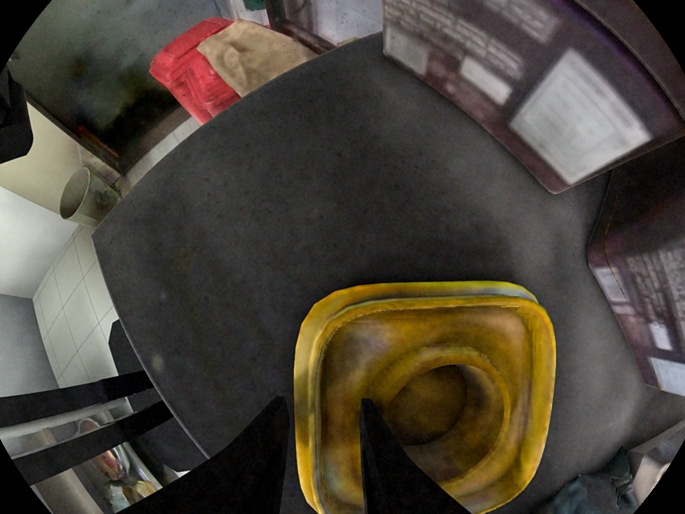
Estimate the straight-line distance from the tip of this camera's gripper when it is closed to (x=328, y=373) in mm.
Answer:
13

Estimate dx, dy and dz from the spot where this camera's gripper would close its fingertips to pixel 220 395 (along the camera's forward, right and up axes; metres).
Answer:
(0.027, -0.053, -0.015)

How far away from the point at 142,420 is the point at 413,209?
27.35 inches

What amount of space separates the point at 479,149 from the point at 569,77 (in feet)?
0.239

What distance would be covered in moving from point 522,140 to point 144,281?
0.226 m

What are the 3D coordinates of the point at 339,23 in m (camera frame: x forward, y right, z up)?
(0.630, -0.011, 0.749)

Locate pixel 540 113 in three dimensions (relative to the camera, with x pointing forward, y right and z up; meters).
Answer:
(0.093, 0.098, 0.071)

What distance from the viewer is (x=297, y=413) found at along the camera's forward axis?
0.084m

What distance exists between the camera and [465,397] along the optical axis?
0.106m

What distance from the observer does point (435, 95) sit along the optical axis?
5.63 inches

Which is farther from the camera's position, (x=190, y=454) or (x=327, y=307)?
(x=190, y=454)

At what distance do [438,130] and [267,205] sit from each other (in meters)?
0.105

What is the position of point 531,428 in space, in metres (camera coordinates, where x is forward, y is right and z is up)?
(0.076, 0.080, -0.072)

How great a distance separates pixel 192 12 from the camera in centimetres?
71.5

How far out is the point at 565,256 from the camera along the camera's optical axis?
0.122 m

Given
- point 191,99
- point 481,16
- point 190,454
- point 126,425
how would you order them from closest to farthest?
point 481,16 → point 126,425 → point 190,454 → point 191,99

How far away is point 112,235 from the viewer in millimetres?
124

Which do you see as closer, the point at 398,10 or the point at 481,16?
the point at 481,16

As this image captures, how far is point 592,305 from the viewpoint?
0.115 metres

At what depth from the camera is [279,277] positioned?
120mm

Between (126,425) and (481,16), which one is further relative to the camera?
(126,425)

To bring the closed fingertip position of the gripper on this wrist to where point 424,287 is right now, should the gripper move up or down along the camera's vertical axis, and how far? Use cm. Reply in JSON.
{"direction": "up", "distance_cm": 4.1}

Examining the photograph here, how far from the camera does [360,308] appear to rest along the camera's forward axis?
0.079m

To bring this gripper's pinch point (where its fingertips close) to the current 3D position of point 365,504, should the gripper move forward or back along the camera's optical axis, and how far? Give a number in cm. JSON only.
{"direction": "back", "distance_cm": 2.5}

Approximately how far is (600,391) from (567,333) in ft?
0.211

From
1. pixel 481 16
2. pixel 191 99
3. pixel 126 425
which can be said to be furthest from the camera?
pixel 191 99

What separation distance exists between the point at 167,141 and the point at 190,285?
1.505 metres
